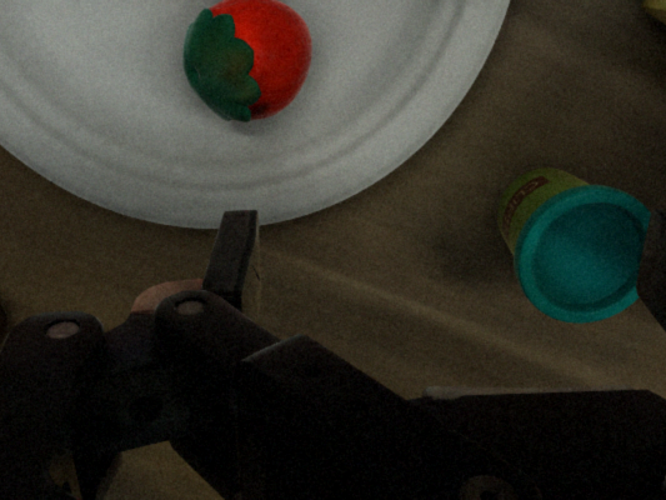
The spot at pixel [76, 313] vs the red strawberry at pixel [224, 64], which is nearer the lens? The spot at pixel [76, 313].
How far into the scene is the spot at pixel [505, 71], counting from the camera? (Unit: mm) 293mm.
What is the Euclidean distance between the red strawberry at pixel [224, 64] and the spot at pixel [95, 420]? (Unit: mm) 154mm.
